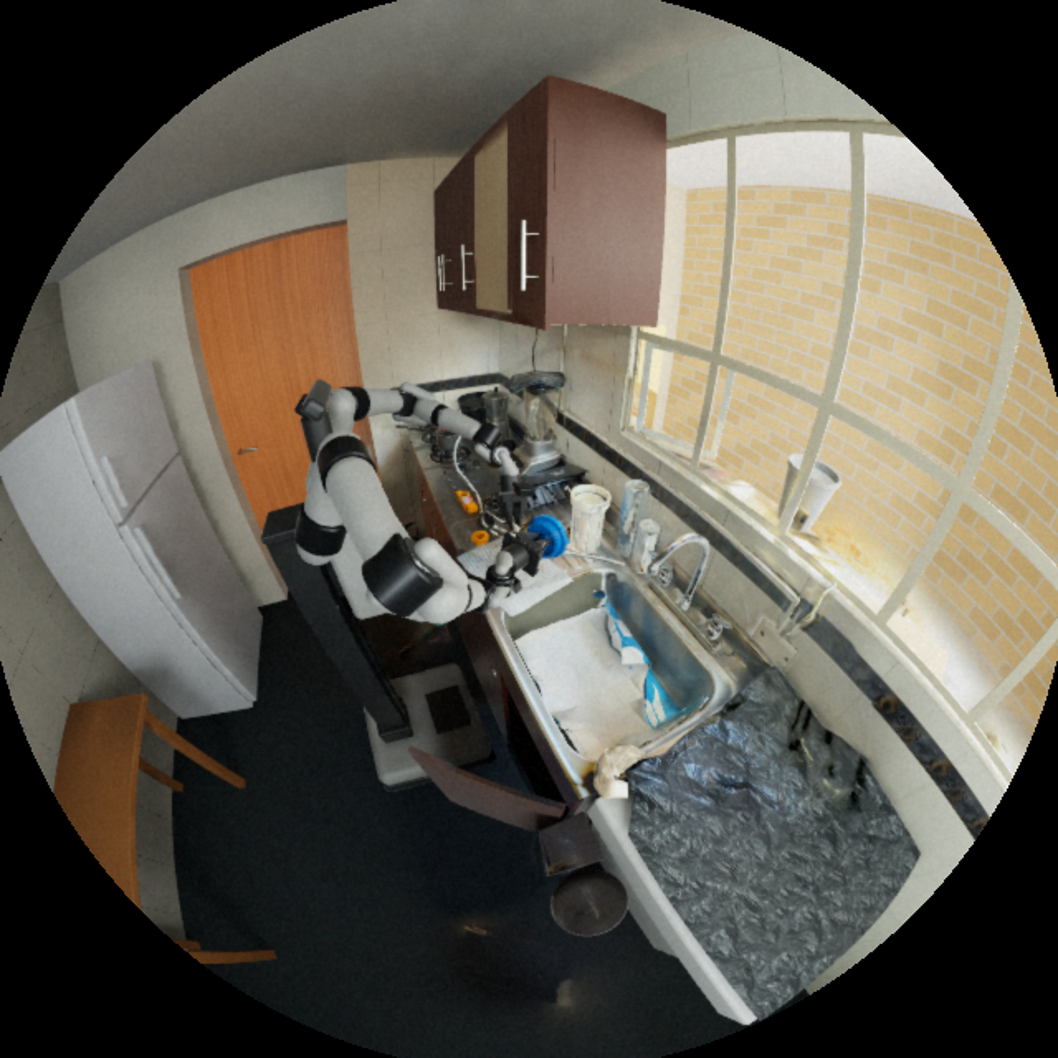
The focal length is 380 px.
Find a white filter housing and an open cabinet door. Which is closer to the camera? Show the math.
White filter housing: pixel (582, 498), depth ≈ 107.2 cm
Open cabinet door: pixel (511, 792), depth ≈ 70.2 cm
Compare the depths: 70.2 < 107.2
Closer: open cabinet door
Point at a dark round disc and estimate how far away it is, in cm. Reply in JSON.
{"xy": [597, 901], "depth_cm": 58.1}
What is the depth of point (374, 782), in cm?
126.4
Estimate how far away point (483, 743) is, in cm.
129.1
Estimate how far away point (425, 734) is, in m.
1.302
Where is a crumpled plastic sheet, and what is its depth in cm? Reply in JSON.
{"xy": [802, 852], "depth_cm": 39.0}
